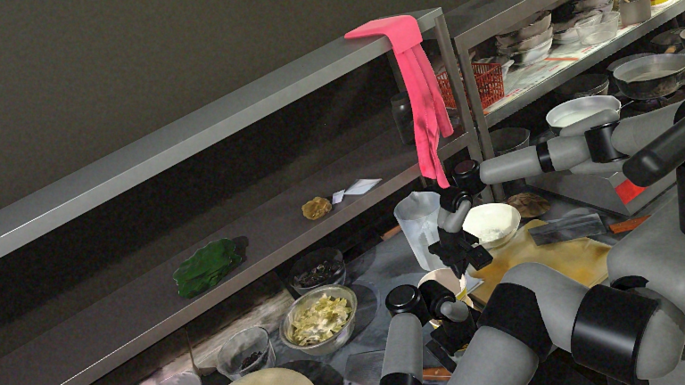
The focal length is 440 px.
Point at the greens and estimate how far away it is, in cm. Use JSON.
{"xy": [192, 274], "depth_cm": 116.3}
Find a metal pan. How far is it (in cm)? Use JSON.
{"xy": [656, 76], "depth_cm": 145.8}
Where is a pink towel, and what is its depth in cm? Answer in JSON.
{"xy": [425, 103], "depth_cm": 121.2}
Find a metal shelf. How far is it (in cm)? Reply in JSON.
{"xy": [562, 76], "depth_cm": 148.5}
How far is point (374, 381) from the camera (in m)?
1.087
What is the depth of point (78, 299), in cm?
138.2
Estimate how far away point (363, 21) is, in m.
1.540
